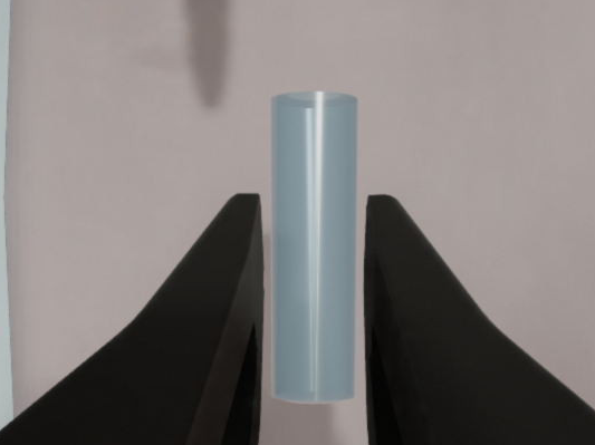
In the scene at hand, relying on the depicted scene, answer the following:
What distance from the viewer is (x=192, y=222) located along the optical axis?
0.584 ft

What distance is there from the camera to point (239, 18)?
180mm

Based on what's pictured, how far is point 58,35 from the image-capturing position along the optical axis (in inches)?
7.09

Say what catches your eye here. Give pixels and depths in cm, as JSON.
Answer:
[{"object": "light blue cylinder", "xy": [305, 202], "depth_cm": 10.3}]

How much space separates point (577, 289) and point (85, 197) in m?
0.09

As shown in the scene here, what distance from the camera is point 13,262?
17.8 centimetres

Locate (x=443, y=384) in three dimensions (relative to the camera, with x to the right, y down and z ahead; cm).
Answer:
(1.0, 1.1, 6.7)

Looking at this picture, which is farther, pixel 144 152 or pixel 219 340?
pixel 144 152

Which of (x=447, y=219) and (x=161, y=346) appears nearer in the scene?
(x=161, y=346)

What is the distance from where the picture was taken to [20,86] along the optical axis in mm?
180

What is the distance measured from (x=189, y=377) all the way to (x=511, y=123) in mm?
124

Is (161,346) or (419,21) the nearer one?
(161,346)

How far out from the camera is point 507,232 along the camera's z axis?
0.18 meters

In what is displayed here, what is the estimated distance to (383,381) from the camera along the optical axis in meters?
0.10

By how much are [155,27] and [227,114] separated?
0.070 ft

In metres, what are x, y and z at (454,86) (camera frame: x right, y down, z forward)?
(0.029, -0.025, 0.179)

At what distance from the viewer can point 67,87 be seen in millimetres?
180
